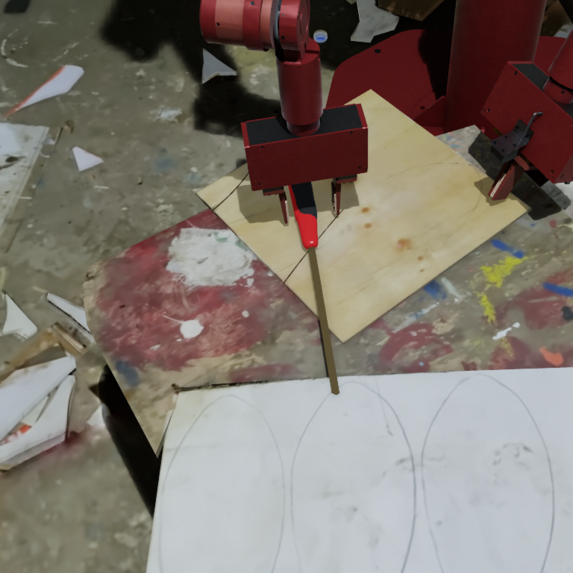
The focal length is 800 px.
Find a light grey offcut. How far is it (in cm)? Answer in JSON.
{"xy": [368, 28], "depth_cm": 197.3}
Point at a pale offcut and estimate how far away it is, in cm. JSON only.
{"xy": [27, 330], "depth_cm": 152.5}
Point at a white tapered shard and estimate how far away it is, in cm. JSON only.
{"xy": [57, 80], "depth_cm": 194.9}
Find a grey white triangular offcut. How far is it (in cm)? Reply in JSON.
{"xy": [223, 69], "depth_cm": 192.6}
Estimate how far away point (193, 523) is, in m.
0.83
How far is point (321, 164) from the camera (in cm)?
94.4
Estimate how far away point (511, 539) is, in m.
0.78
